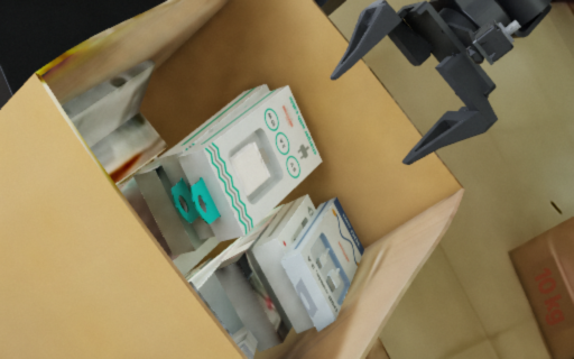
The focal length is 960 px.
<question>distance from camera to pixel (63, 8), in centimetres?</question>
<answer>168.1 cm.</answer>
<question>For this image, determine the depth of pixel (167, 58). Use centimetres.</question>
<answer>109.1 cm.</answer>
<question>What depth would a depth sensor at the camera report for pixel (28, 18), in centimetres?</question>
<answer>161.1 cm.</answer>
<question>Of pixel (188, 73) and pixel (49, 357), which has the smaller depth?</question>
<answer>Pixel (49, 357).</answer>
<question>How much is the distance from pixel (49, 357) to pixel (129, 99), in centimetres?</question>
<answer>33.6 cm.</answer>
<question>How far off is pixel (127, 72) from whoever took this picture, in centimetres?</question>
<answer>99.0 cm.</answer>
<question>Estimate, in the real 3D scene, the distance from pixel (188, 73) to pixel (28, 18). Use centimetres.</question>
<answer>63.4 cm.</answer>
